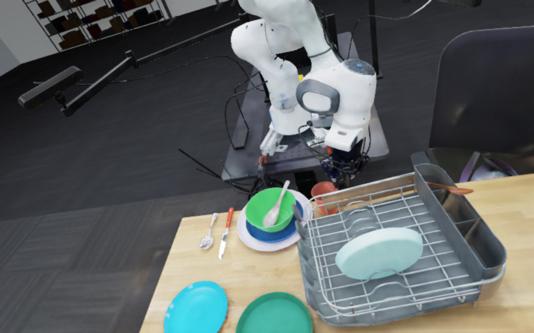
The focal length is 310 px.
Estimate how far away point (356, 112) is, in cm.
71.2
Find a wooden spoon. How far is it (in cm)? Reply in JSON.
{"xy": [454, 189], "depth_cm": 67.3}
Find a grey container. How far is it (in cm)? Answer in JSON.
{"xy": [469, 232], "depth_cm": 66.6}
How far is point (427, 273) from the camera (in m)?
0.703
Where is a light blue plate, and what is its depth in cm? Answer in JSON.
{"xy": [368, 250], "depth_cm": 61.8}
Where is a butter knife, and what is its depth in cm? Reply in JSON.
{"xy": [229, 216], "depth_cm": 104.9}
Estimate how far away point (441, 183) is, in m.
0.779
